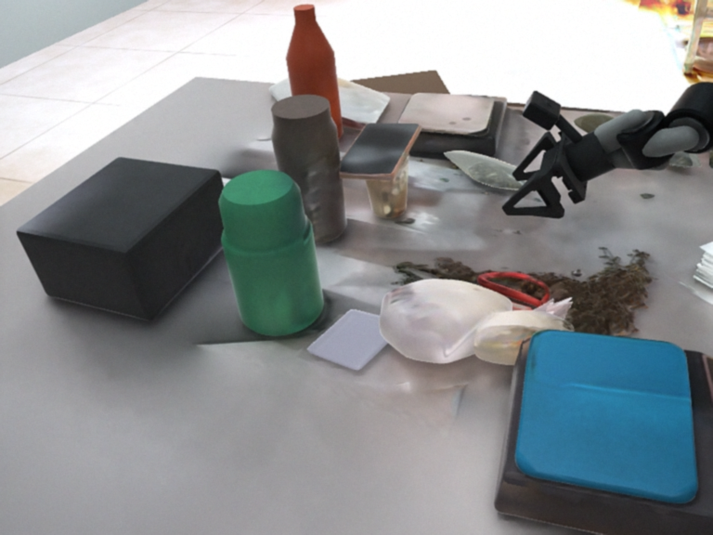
depth reading for the black box at (99, 241): 31 in
depth reading for the white plastic sack at (436, 314): 27 in
depth reading for the green flask at (289, 262): 29 in
depth reading for the pale green bag at (494, 169): 39 in
depth reading for the spot at pixel (52, 466): 26 in
depth reading for the spot at pixel (576, 239): 35 in
depth at the spot at pixel (144, 364): 30 in
farther from lens, the spot at pixel (544, 369) or the spot at pixel (142, 221): The spot at pixel (142, 221)
